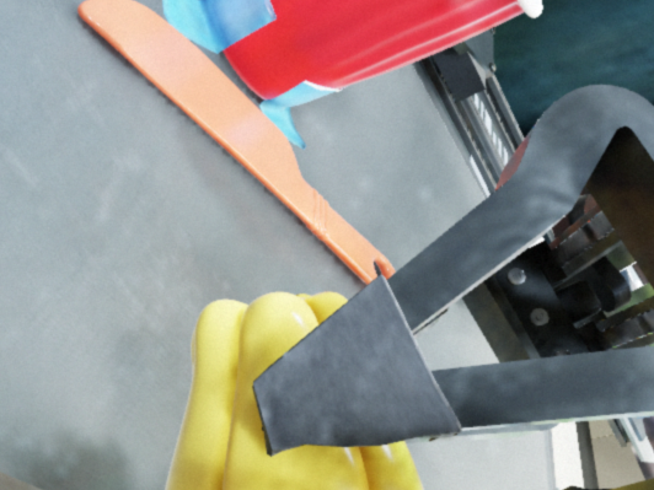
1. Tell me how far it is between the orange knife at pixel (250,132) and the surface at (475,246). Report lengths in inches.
Roughly 7.0 inches.
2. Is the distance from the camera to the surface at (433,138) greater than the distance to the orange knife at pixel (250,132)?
Yes
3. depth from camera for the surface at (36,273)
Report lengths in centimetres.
Looks like 16.0 centimetres.
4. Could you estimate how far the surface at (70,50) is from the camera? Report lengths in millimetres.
202 millimetres.
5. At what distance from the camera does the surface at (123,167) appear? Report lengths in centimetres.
Maybe 20.4 centimetres.
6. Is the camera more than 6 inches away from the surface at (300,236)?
Yes
